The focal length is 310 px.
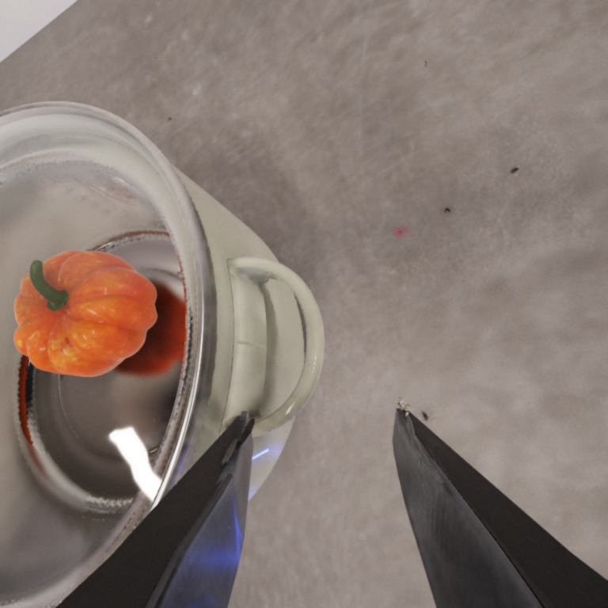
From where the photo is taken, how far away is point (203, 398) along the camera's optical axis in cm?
10.3

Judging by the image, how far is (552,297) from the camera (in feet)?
0.651

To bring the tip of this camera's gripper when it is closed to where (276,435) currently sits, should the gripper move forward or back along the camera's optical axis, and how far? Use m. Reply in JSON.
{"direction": "forward", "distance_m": 0.090}

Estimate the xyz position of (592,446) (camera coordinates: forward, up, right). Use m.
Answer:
(0.178, -0.082, 0.166)

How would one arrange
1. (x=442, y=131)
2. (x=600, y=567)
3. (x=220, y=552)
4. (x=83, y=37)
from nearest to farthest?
1. (x=220, y=552)
2. (x=600, y=567)
3. (x=442, y=131)
4. (x=83, y=37)

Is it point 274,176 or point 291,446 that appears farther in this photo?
point 274,176

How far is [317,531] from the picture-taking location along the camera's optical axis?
0.678ft

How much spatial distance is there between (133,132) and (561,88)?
0.944ft

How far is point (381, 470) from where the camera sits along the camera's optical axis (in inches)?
8.04

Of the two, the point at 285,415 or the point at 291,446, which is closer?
the point at 285,415

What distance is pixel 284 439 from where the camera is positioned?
18.3 cm

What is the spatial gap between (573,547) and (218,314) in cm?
23.0

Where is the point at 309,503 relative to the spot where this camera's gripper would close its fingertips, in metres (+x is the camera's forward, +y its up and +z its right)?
(0.134, -0.105, 0.000)

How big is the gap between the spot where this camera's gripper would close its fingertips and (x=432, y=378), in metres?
0.154

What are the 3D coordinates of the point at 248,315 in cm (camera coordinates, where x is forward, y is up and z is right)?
(13.0, -0.5, -2.4)

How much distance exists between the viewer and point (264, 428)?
108 mm

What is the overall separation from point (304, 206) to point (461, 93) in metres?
0.150

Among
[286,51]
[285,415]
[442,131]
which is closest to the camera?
[285,415]

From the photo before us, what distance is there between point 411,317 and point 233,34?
34.5cm

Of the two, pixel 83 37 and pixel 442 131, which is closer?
pixel 442 131

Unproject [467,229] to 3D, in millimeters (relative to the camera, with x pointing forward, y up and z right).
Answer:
(221, 54, 117)

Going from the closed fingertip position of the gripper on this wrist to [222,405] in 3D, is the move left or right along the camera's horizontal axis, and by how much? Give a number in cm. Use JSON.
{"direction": "left", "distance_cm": 3.4}

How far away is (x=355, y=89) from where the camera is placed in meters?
0.271

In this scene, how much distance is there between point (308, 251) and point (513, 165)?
0.524 ft

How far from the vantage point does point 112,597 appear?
35mm

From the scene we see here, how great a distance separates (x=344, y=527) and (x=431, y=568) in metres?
0.177

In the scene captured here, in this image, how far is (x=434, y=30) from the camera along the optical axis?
262 millimetres
